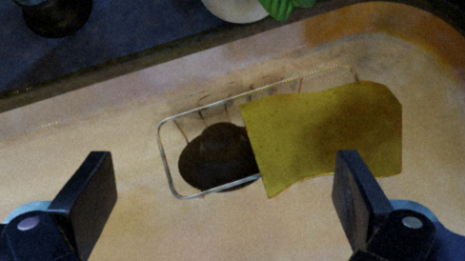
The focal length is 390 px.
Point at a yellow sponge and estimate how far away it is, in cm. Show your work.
Location: (367, 117)
Edges: (252, 150), (402, 122)
Span in pixels = sqrt((402 - 252)^2 + (150 - 122)^2) = 153 px
Physical span: about 11.5 cm
Depth = focal length * physical span / span in pixels = 390 * 11.5 / 153 = 29.3 cm
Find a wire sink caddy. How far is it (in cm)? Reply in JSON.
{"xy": [302, 76], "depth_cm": 32.0}
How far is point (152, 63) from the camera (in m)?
0.269
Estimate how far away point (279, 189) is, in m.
0.286
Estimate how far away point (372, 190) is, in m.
0.113
